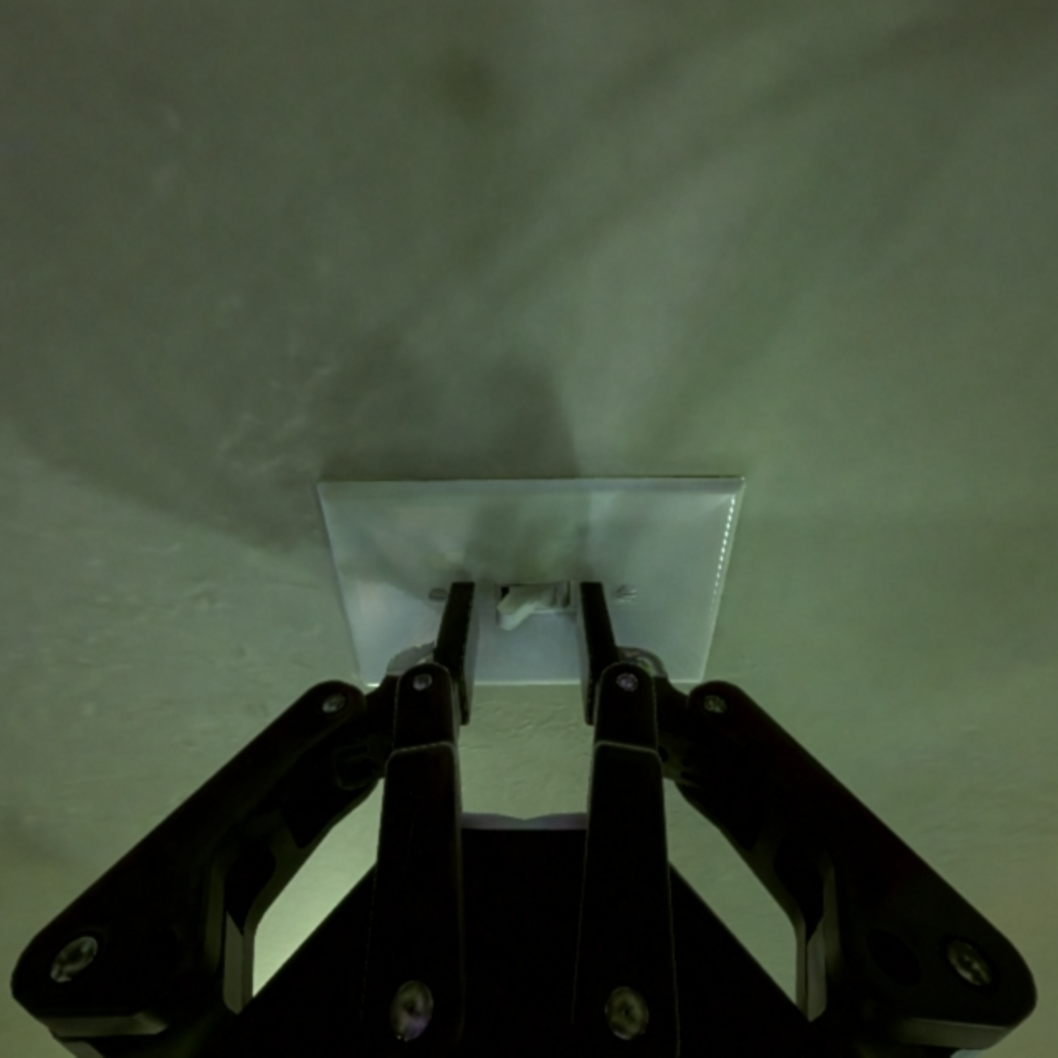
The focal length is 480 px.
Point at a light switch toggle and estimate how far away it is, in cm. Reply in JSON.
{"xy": [524, 602], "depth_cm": 14.8}
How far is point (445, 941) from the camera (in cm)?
6.2
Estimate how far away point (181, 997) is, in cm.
6.3
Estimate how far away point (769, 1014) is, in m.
0.061
